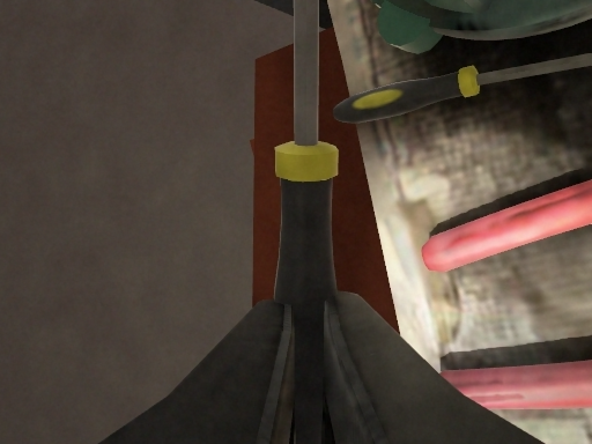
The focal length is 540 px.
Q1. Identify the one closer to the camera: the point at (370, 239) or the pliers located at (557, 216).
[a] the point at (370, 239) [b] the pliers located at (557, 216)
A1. [b]

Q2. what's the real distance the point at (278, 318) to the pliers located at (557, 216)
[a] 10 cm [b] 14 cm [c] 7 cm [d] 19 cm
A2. [a]

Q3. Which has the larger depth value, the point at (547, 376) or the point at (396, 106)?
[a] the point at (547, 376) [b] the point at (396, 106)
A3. [b]

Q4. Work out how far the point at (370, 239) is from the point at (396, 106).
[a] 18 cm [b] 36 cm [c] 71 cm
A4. [b]

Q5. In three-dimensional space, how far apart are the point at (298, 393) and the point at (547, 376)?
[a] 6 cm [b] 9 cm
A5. [b]

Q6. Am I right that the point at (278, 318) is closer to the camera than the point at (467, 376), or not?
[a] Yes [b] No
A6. [a]

